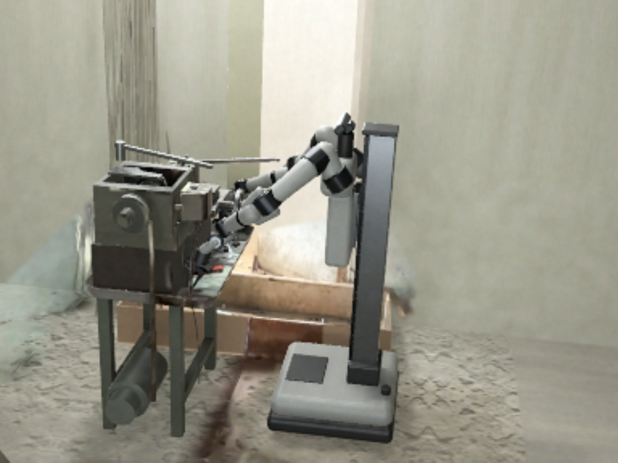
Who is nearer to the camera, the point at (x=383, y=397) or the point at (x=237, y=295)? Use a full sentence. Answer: Checking the point at (x=383, y=397) against the point at (x=237, y=295), the one with less depth is the point at (x=383, y=397).
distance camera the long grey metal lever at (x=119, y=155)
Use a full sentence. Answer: The camera sees the long grey metal lever at (x=119, y=155) at a depth of 10.3 feet.
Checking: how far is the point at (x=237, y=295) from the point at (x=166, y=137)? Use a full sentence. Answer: The distance of the point at (x=237, y=295) from the point at (x=166, y=137) is about 2.8 feet.
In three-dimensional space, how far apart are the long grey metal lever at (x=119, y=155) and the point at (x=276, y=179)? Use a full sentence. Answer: The distance separating the long grey metal lever at (x=119, y=155) and the point at (x=276, y=179) is roughly 2.4 feet.
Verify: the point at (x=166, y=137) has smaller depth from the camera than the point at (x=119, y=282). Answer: No.
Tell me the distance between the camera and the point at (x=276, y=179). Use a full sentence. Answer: Looking through the camera, the point at (x=276, y=179) is about 12.0 feet away.
